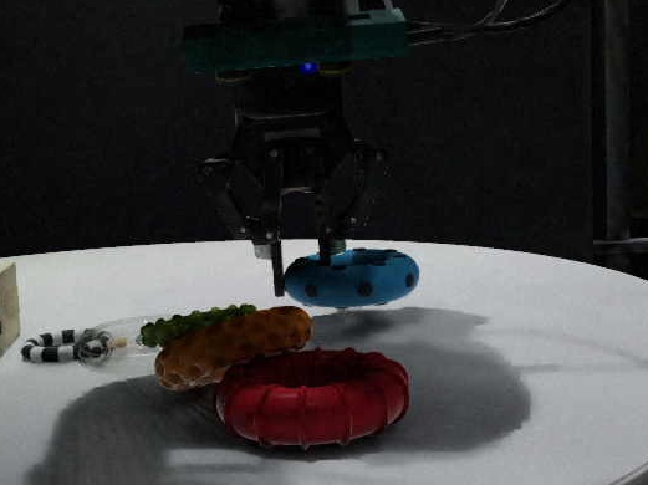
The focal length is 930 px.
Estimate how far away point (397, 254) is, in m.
0.66
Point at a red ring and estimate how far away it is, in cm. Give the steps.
Position in the image: (279, 408)
Edge pixels: (212, 406), (409, 389)
Apparent span = √((409 − 212)² + (406 − 389)²) = 198 px
Real span ≈ 9.4 cm
Distance from the camera = focal length × real span / apparent span = 930 × 9.4 / 198 = 44.2 cm
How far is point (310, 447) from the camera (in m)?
0.42
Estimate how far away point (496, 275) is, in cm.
81.7
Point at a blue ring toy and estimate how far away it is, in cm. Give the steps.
Position in the image: (326, 284)
Edge pixels: (282, 285), (419, 271)
Apparent span = √((419 − 282)² + (285 − 271)²) = 138 px
Real span ≈ 9.5 cm
Distance from the camera = focal length × real span / apparent span = 930 × 9.5 / 138 = 64.0 cm
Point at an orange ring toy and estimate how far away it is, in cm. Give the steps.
Position in the image: (268, 330)
Edge pixels: (156, 375), (309, 317)
Apparent span = √((309 − 156)² + (375 − 317)²) = 164 px
Real span ≈ 8.6 cm
Distance from the camera = focal length × real span / apparent span = 930 × 8.6 / 164 = 48.8 cm
